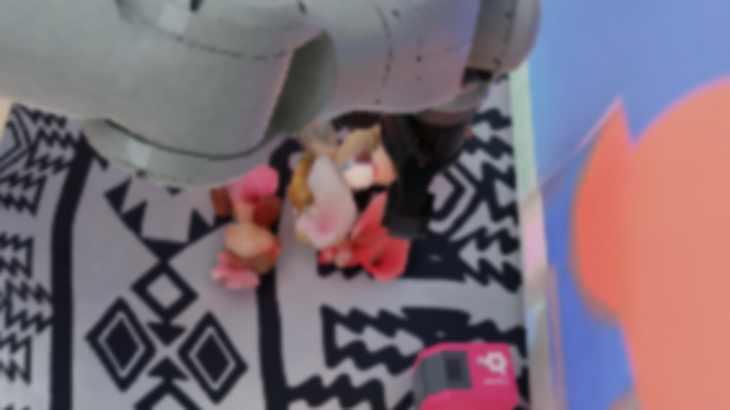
Let me know the depth of the pink pencil sharpener at (x=452, y=372). (Unit: inches)
Answer: 41.5 in
What's the camera's distance to point (x=617, y=210) in inches?
Answer: 41.2 in
Calculate the distance from point (x=166, y=11) to point (x=264, y=179). (Unit: inches)
Answer: 21.9 in
Tell me whether point (x=166, y=11) is closer to the camera than point (x=519, y=202).
Answer: yep
Depth estimate for point (x=571, y=55), please. (Unit: inches)
Answer: 46.8 in
depth of point (x=597, y=29)
(Unit: inches)
Answer: 45.3 in
Calculate the distance from the pink pencil sharpener at (x=452, y=372) to point (x=571, y=55). (Unit: inches)
Answer: 13.2 in
How far is point (x=607, y=39) from where the picture was taken in inches?
Answer: 44.4 in
